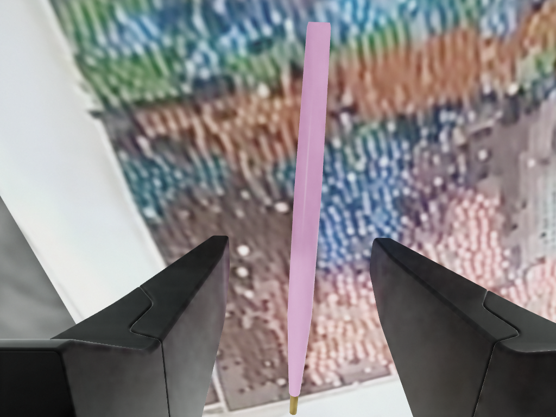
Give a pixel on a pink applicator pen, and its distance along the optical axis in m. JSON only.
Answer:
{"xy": [301, 304], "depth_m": 0.122}

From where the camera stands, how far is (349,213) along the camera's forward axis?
0.120m

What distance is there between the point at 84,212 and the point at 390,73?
0.088m

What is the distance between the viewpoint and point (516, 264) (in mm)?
129

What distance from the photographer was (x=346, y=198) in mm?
118

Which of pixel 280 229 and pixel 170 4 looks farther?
pixel 280 229

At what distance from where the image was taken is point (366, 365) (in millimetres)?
143

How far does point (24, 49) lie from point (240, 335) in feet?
0.320

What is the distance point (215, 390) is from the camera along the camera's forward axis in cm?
14.5

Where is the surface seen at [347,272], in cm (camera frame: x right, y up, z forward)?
(2.1, -1.9, 12.8)

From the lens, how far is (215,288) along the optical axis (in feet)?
0.291

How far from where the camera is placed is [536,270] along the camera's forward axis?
0.131m

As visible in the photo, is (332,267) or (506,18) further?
(332,267)

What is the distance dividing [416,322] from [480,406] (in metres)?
0.021

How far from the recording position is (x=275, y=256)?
0.124m

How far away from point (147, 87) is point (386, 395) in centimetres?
12.6

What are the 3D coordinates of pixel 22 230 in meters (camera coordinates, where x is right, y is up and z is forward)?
(-0.070, -0.006, 0.117)
